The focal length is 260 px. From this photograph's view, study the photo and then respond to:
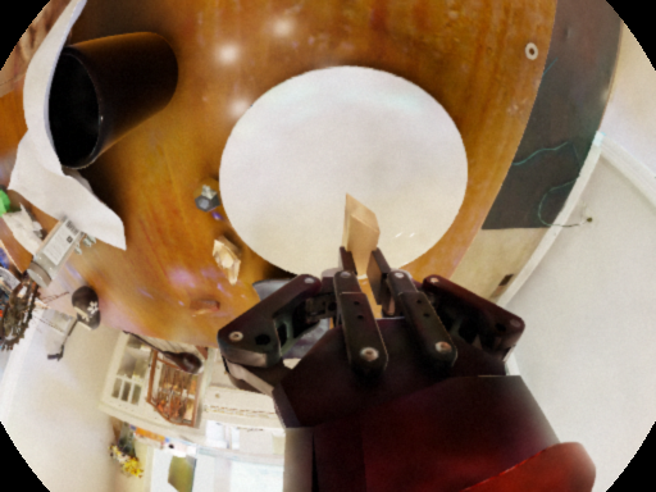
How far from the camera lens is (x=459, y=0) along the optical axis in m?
0.11

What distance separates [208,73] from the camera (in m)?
0.15

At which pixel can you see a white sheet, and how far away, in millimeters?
(54, 181), 193 millimeters

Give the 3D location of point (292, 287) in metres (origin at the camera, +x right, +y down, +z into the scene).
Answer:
(-0.016, 0.019, 0.114)

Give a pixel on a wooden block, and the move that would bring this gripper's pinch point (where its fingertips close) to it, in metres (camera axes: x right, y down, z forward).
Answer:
(358, 233), offset (-0.003, -0.017, -0.022)

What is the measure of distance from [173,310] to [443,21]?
543 millimetres

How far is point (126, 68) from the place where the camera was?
89mm

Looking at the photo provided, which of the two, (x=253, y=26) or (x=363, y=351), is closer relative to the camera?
(x=363, y=351)

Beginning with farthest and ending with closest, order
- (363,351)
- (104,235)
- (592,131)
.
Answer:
(592,131), (104,235), (363,351)

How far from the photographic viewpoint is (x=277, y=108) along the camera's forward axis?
16.5 cm

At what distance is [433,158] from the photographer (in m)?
0.20

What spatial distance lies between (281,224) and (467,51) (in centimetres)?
23.6

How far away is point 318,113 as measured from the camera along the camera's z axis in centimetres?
17.8

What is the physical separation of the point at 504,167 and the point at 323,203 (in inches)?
7.64

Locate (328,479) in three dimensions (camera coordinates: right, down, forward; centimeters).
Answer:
(0.0, 4.3, 3.4)

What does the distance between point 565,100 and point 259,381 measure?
61.83 inches

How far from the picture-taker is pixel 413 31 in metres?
0.14

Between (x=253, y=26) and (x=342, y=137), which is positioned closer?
(x=253, y=26)

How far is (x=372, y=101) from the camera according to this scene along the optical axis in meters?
0.17
